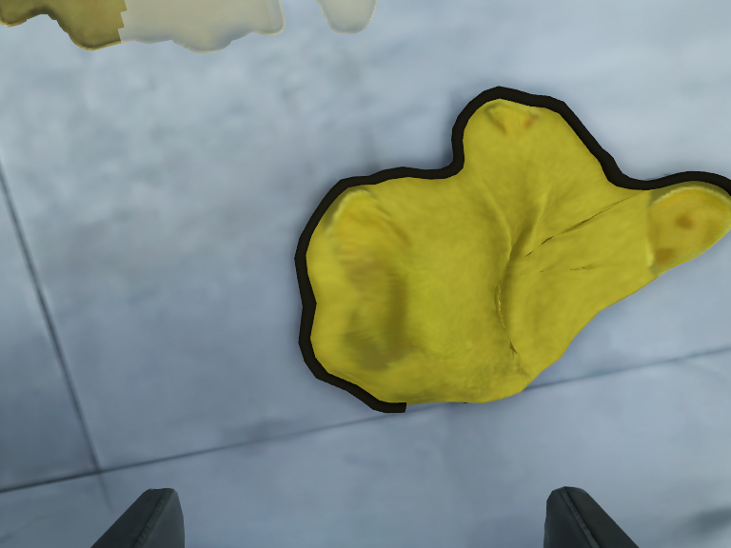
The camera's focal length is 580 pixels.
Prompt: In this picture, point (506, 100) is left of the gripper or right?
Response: right

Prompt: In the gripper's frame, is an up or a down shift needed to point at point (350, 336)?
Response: down

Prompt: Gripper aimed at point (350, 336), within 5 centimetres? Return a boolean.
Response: false

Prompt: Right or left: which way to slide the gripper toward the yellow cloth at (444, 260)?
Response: right

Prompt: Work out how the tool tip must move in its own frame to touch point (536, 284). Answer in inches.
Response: right 3.9 inches, down 3.6 inches, forward 8.3 inches

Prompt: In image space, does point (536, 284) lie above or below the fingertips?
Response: above

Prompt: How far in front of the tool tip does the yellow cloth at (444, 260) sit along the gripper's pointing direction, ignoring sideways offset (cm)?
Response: about 21.2 centimetres

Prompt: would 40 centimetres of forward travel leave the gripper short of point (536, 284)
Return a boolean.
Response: false

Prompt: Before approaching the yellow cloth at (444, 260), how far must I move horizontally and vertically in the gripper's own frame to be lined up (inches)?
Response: right 1.8 inches, down 2.9 inches

